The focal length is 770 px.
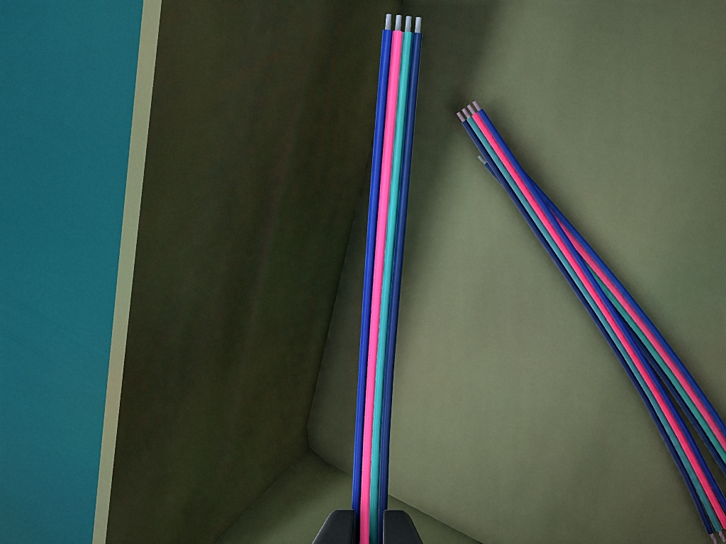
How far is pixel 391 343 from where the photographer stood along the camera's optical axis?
10.3 centimetres

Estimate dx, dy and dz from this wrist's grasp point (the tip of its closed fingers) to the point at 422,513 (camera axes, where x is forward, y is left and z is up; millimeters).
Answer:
(75, -13, -19)

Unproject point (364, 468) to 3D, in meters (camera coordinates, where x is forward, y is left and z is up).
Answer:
(0.106, 0.000, -0.027)

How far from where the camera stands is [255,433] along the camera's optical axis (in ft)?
0.530

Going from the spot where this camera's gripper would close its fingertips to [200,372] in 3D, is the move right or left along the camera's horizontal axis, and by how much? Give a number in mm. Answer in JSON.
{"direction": "left", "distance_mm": 28}

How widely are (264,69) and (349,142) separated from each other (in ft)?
0.133

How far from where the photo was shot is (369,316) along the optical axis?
0.104 meters

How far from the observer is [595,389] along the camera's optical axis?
15.7 cm

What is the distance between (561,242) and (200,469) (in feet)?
0.261

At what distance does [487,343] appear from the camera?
164mm

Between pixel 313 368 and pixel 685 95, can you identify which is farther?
pixel 313 368

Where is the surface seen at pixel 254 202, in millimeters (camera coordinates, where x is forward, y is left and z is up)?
(124, 18, 11)

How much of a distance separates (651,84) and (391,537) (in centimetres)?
9.0

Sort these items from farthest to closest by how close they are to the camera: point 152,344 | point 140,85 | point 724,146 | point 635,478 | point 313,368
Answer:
point 313,368 > point 635,478 > point 724,146 > point 152,344 > point 140,85

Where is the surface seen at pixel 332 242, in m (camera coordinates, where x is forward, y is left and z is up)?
(0.162, 0.006, 0.006)

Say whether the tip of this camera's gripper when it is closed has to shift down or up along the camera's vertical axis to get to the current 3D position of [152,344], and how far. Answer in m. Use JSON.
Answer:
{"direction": "up", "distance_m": 0.028}

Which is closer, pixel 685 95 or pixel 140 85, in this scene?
pixel 140 85

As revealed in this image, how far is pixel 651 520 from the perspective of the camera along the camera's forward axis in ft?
0.524

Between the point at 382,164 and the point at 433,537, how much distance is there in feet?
0.352

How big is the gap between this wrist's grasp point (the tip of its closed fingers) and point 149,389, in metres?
0.040

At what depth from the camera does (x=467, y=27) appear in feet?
0.477

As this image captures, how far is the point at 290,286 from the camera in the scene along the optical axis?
0.492 ft

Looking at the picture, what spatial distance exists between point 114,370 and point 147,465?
0.023 m

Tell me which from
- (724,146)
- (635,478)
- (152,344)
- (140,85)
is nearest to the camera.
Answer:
(140,85)

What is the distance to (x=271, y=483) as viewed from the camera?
177 millimetres

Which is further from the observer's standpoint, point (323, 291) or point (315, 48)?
point (323, 291)

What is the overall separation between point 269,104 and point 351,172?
4.2 centimetres
